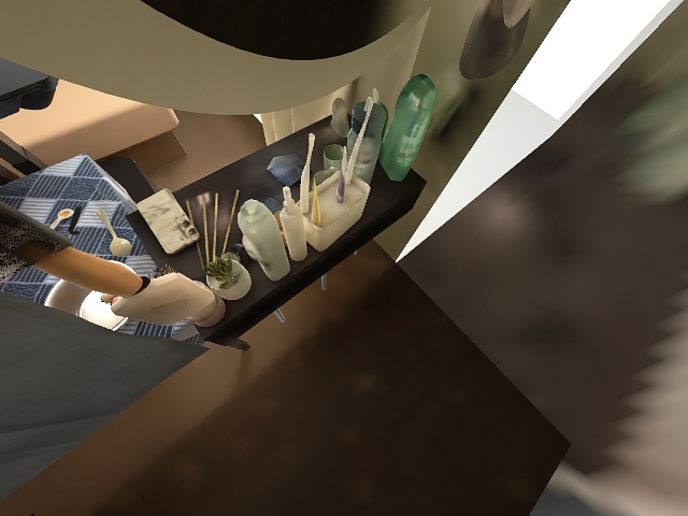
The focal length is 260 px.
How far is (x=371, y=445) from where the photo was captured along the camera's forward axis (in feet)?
3.72

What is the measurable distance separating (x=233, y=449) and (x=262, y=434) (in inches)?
4.92

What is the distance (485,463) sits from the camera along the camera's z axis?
1.14 m

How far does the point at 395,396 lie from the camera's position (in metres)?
1.22

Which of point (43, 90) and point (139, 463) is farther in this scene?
point (139, 463)

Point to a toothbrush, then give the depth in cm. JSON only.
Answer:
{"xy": [305, 195], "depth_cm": 49.6}

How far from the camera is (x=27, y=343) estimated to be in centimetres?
24.8

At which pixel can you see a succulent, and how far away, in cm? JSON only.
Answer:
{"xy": [226, 283], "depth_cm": 46.2}

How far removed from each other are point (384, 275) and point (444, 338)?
45.5 cm

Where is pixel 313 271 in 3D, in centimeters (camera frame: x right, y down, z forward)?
(-7.5, 3.3, 63.2)

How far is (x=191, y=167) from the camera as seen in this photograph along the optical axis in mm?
1671

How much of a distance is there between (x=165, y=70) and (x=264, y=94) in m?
0.08

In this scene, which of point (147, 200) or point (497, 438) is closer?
point (147, 200)

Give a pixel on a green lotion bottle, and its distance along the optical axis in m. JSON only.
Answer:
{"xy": [248, 220], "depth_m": 0.362}

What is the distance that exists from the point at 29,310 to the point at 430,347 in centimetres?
138.5

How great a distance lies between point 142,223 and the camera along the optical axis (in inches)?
23.14

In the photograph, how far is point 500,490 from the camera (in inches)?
43.55

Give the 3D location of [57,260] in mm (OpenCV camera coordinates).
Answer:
(-218, 2, 195)

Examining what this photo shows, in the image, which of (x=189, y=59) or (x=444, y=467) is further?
(x=444, y=467)

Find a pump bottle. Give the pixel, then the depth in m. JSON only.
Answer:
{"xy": [291, 229], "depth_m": 0.450}

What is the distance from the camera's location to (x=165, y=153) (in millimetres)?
1594
